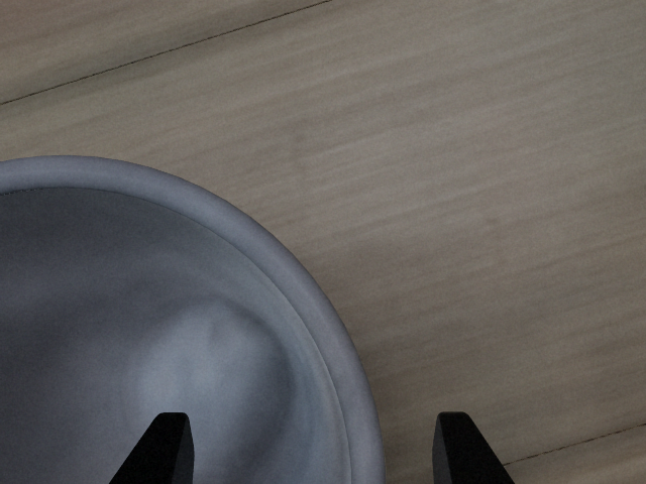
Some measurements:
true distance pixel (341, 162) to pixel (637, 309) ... 10 centimeters
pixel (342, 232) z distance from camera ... 24 centimeters
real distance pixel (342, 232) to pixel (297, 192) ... 2 centimeters
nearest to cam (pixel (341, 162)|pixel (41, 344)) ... pixel (41, 344)
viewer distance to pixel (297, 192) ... 24 centimeters
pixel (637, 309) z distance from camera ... 23 centimeters
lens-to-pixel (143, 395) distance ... 23 centimeters
